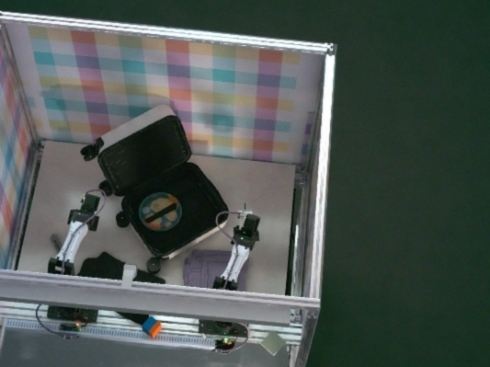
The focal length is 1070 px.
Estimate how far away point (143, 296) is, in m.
3.364
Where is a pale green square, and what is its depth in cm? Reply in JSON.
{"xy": [272, 339], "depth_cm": 431.9}
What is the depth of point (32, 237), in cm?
445.7
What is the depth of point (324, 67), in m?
3.971
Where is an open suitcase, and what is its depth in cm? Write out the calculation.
Position in the image: (124, 157)
Opposite edges: (123, 125), (189, 247)
Apparent span = sqrt((189 - 123)^2 + (247 - 125)^2) = 139 px
Actual span ≈ 57.0 cm
Depth = focal length * actual span / apparent span = 1070 * 57.0 / 139 = 438.8 cm
